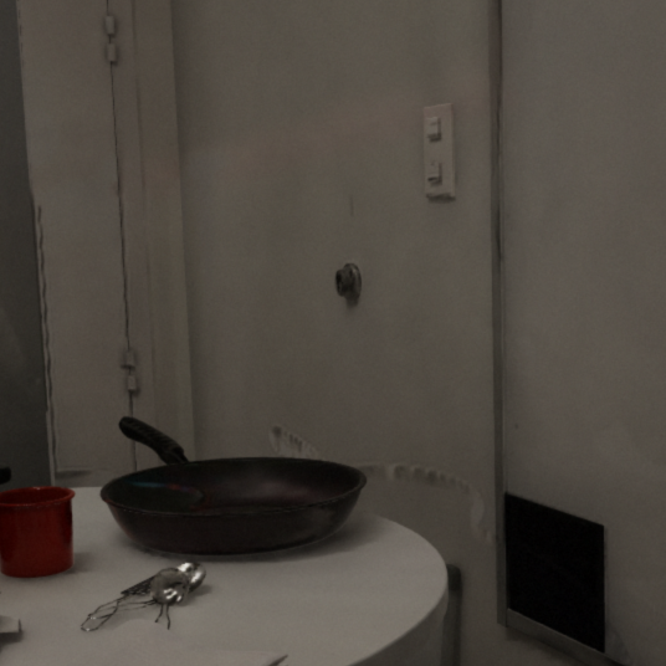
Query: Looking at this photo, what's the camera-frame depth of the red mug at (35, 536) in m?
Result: 1.33 metres
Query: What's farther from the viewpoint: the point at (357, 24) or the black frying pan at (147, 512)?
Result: the point at (357, 24)
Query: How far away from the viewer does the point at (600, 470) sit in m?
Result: 1.49 metres
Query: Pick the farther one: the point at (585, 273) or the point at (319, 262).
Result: the point at (319, 262)
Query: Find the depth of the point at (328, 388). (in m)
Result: 2.19 metres
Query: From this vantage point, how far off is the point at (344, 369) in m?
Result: 2.13 metres
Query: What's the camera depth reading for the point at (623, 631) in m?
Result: 1.47 metres
